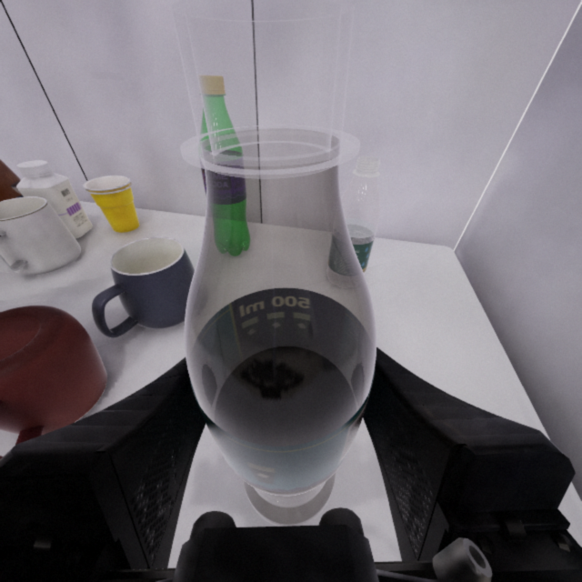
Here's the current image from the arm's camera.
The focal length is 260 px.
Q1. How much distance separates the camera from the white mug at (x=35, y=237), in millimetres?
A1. roughly 371mm

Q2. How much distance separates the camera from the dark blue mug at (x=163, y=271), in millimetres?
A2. roughly 274mm

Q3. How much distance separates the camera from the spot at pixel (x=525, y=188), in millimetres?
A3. roughly 347mm

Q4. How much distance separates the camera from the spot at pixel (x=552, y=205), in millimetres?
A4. roughly 304mm

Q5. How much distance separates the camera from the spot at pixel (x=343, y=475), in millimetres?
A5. roughly 213mm

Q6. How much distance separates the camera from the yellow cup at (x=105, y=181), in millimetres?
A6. roughly 486mm

